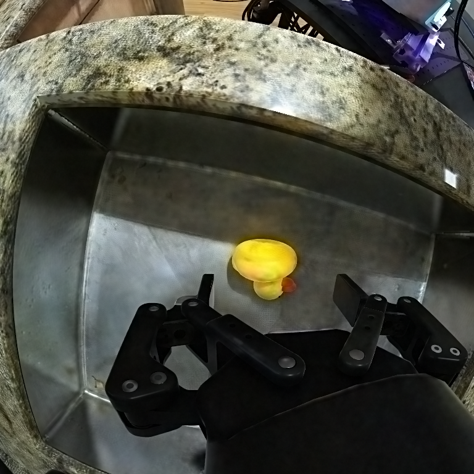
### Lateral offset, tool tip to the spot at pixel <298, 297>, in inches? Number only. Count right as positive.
+2.1

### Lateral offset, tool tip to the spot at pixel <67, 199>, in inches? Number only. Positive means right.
-8.5

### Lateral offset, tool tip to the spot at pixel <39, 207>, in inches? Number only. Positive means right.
-8.5

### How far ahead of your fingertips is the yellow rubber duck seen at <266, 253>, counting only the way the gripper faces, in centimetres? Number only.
7.4

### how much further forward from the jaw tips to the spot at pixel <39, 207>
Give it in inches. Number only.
0.6

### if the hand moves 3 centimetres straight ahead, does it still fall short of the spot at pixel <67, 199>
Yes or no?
Yes.

